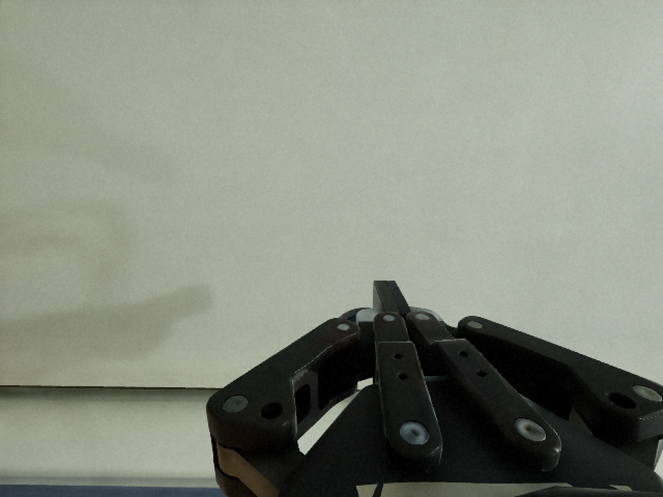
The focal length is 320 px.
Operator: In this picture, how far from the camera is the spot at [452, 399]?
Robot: ~89 mm
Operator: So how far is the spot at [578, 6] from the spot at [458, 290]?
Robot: ~215 mm
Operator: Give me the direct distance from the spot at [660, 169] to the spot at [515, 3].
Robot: ~167 mm
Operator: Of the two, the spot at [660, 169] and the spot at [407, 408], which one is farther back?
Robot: the spot at [660, 169]
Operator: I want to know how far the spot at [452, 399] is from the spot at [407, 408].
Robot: ~20 mm
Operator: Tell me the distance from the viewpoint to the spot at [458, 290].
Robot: ~275 mm
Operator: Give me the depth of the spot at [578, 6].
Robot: ~215 mm
